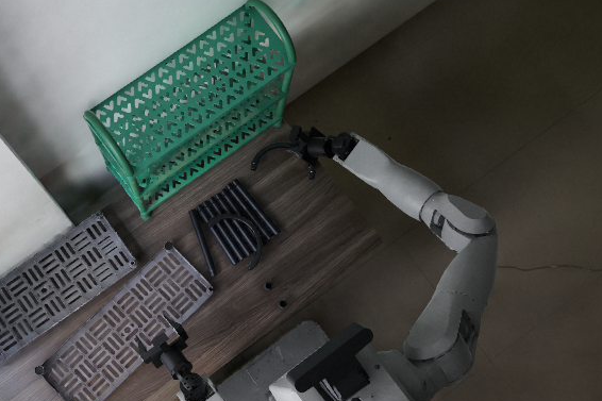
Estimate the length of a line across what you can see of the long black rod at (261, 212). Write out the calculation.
Physical size ≈ 21.1 cm
Opposite edges: (234, 180), (278, 233)
Size in pixels = √((278 - 234)² + (233 - 180)²) = 69 px
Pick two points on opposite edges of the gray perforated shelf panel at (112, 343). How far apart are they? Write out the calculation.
Physical size ≈ 54.3 cm
Opposite edges: (59, 394), (192, 267)
Size in pixels = √((192 - 59)² + (394 - 267)²) = 184 px
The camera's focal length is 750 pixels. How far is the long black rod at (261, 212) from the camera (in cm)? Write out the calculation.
Distance from the camera = focal length · physical size / size in pixels = 750 · 21.1 / 69 = 229.3 cm
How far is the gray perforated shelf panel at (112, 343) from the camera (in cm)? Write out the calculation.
Distance from the camera = focal length · physical size / size in pixels = 750 · 54.3 / 184 = 221.3 cm
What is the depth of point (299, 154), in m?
2.203
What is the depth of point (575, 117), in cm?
309.9
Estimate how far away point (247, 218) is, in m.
2.251
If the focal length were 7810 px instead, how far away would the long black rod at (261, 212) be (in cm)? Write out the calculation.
Distance from the camera = focal length · physical size / size in pixels = 7810 · 21.1 / 69 = 2388.3 cm
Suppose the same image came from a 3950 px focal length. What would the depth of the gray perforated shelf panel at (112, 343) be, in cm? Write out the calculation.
Distance from the camera = focal length · physical size / size in pixels = 3950 · 54.3 / 184 = 1165.7 cm
